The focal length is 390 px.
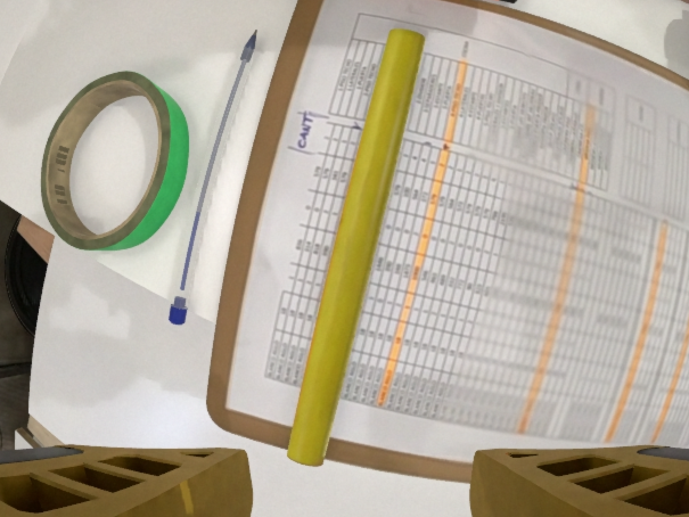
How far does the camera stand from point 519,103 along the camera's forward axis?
0.152 meters

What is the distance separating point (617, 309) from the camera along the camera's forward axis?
0.147 meters

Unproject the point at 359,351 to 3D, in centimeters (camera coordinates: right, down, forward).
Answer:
(0.6, 3.9, 16.0)

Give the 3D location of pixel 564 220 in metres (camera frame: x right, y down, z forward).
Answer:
(0.095, -0.016, 0.150)

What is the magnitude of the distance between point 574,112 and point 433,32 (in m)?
0.075

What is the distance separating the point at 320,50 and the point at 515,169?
0.102m

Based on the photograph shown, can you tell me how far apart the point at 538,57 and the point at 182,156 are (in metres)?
0.173

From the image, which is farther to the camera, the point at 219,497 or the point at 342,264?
the point at 342,264

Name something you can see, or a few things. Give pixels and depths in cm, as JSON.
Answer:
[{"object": "yellow tube", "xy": [396, 105], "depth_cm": 15.3}, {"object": "ballpoint pen", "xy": [219, 136], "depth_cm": 16.2}, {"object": "clipboard", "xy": [577, 276], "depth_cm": 14.9}, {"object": "green tape roll", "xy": [169, 148], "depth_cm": 15.3}]

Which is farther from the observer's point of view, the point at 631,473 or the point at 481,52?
the point at 481,52

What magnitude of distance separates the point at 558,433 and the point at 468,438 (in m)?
0.045

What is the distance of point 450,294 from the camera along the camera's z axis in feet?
0.510

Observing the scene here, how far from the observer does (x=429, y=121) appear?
156mm

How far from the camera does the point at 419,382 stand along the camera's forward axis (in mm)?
157

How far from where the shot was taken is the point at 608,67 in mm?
146

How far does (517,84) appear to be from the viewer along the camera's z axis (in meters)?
0.152

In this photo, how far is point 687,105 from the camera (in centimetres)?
14.0

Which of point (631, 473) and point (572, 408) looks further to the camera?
point (572, 408)
